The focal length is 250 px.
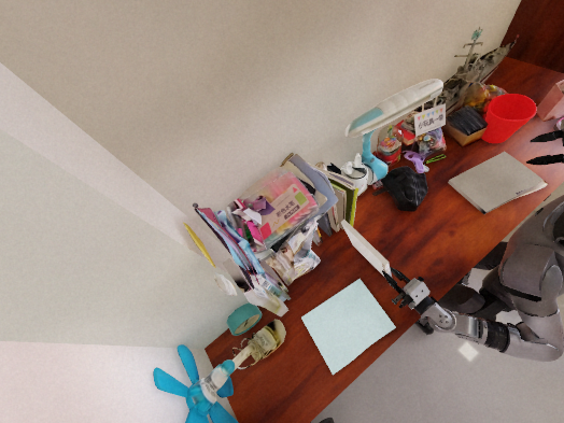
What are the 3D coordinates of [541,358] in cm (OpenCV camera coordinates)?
(56.3, 31.8, 53.1)

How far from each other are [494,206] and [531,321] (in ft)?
1.53

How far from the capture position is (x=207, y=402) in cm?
61.3

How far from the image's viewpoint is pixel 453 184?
91.8 cm

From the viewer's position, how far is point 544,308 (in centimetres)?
47.9

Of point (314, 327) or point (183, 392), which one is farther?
point (314, 327)

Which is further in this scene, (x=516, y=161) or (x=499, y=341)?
(x=516, y=161)

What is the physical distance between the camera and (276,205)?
2.286 feet

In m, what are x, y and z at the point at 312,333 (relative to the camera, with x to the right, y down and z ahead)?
(0.102, 0.392, 0.808)

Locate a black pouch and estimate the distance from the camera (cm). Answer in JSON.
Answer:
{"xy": [404, 179], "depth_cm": 94.4}

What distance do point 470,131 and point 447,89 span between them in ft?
0.69

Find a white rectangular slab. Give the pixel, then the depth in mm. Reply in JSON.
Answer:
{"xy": [369, 248], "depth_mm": 668}

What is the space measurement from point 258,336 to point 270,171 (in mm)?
526

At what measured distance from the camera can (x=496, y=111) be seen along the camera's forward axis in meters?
0.96

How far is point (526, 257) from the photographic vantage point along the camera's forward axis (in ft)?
1.61

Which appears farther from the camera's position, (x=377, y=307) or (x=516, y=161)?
(x=516, y=161)

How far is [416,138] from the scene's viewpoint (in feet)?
3.20

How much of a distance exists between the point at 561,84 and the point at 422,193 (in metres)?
0.63

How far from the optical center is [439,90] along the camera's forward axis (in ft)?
2.15
